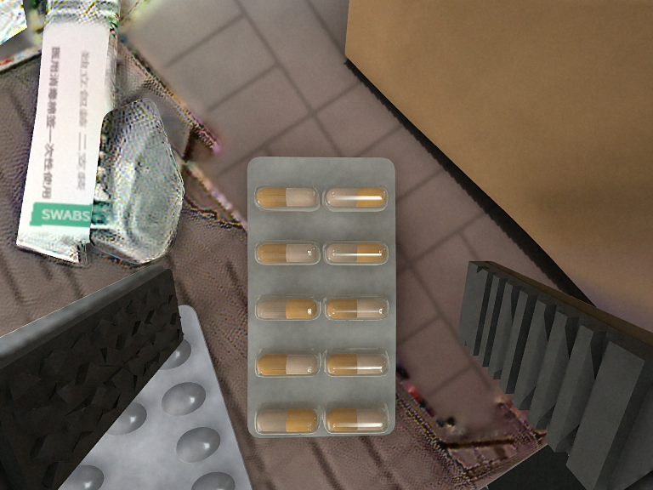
Question: Please tell me the depth of the orange capsule blister pack at (327, 390) as seen from the camera.
Answer: 92 mm

Question: Find which of the spot at (99, 185) and the spot at (22, 410) lies farther from the camera.
Answer: the spot at (99, 185)

Question: What's the depth to the spot at (191, 358)?
Answer: 91 mm

Question: Find the depth of the clear film wrapper at (136, 166).
Answer: 88 mm

